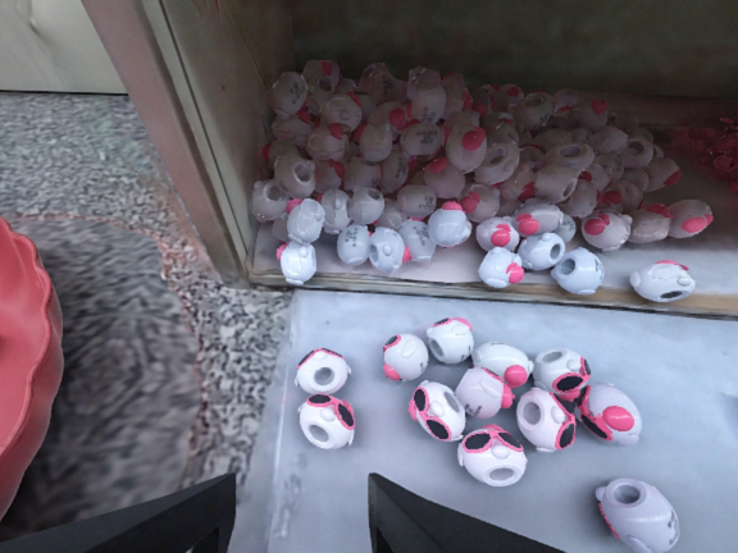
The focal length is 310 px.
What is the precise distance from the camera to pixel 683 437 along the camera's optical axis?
17.9 cm

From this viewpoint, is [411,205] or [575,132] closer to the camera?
[411,205]

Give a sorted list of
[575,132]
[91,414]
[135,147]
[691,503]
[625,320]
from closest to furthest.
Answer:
[91,414] → [691,503] → [625,320] → [575,132] → [135,147]

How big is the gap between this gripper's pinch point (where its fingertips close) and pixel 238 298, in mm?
130

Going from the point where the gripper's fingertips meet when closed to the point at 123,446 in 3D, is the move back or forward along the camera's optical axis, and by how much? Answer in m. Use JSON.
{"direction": "forward", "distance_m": 0.046}

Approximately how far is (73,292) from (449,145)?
0.257m

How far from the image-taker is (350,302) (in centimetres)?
19.5

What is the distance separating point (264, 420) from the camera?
154 mm

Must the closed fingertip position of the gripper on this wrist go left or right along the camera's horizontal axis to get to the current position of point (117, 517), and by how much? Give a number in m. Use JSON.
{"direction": "left", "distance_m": 0.021}

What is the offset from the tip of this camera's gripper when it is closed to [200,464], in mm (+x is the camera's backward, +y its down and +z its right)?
(-48, 25, -62)

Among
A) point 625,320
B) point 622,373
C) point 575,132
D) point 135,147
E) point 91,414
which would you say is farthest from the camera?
point 135,147

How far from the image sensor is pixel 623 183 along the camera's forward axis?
0.241 meters

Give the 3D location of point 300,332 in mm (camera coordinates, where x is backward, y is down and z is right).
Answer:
(-180, 33, -44)

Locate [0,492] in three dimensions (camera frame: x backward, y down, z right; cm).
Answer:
(-9.3, 7.9, -13.6)

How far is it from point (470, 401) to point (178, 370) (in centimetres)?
15.5

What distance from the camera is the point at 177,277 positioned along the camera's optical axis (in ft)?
0.634

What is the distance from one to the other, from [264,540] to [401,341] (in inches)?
4.23

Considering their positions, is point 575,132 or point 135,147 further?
point 135,147

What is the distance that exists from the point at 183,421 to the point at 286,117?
185 millimetres

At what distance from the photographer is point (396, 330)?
0.190 meters

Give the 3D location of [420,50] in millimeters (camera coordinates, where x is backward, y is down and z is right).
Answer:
(-311, -222, 45)

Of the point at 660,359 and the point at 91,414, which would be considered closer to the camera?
the point at 91,414

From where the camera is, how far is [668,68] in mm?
345

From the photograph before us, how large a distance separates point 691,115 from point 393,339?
1.308 ft

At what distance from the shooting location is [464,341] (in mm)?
164

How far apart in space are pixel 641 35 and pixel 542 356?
1.093 ft

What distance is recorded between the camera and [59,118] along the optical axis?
278 millimetres
